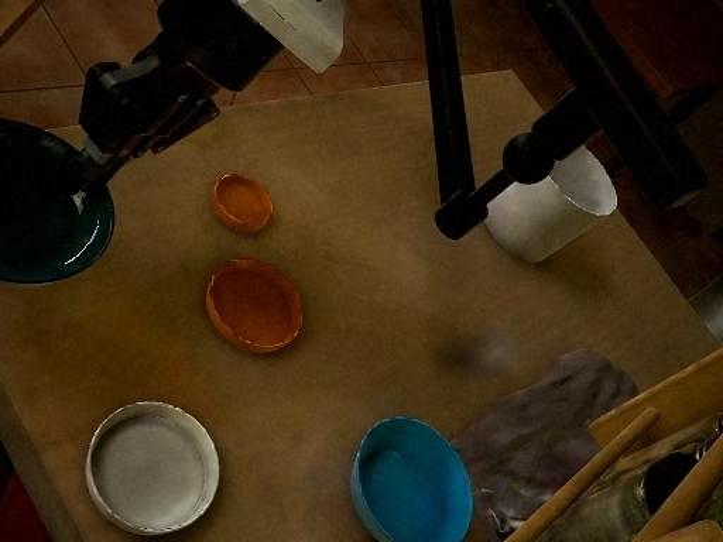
From where the picture was taken, the round shallow container at 156,467 is about 0.563 m away.
Of the pair the surface at 596,175 and the orange round container at 267,309, the one farther out is the surface at 596,175.
The blue dish at 415,466 lies at roughly 0.693 m from the camera.
The depth at the small orange container at 253,203 is 0.756 m.
Of the surface at 538,426 and the surface at 486,116, the shallower in depth is the surface at 538,426.
The surface at 538,426 lies at a distance from the round shallow container at 156,467 of about 0.373 m.
